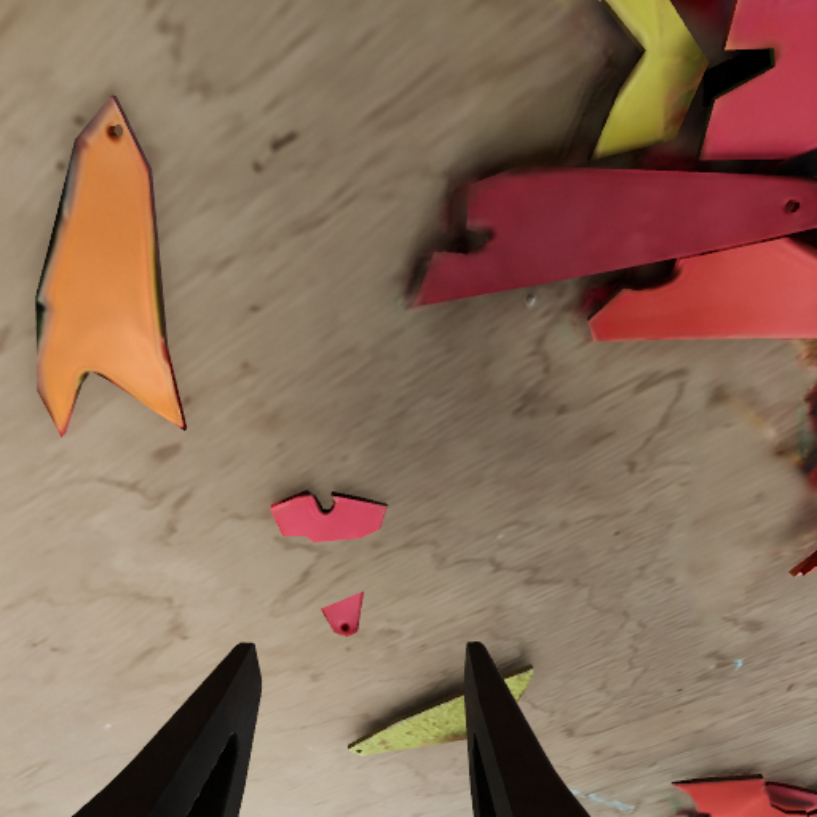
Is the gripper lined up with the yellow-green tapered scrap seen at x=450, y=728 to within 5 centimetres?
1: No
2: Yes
1
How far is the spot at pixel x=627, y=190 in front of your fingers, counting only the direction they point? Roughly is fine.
4 centimetres.
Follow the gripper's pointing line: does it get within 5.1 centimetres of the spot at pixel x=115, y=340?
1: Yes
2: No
2
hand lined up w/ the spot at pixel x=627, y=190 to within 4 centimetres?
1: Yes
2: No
2
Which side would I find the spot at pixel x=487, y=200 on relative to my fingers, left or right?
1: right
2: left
1
